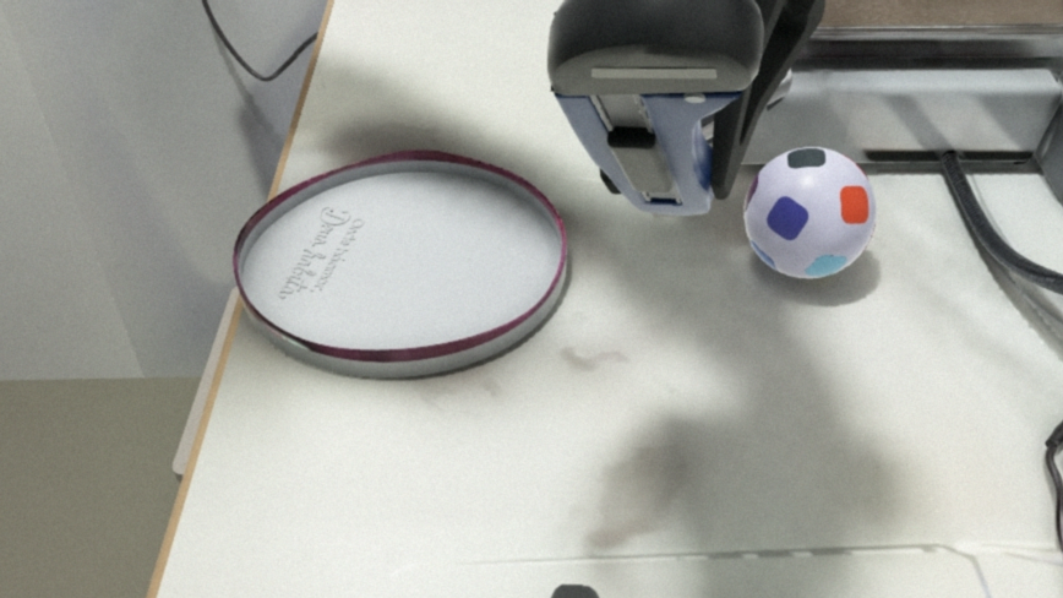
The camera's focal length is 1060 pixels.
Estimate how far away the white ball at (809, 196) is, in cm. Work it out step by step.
True size ≈ 6.6 cm
Opposite edges: (809, 147), (809, 278)
Size in the image = 278 − 147 = 131 px
Distance = focal length × true size ÷ size in the image = 1060 × 6.6 ÷ 131 = 53.4 cm
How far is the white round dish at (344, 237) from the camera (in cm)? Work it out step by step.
True size ≈ 17.7 cm
Opposite edges: (245, 311), (561, 220)
Size in the image = √((561 − 245)² + (311 − 220)²) = 329 px
Distance = focal length × true size ÷ size in the image = 1060 × 17.7 ÷ 329 = 57.0 cm
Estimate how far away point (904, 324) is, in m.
0.538
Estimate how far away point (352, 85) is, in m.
0.712
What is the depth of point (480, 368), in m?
0.514
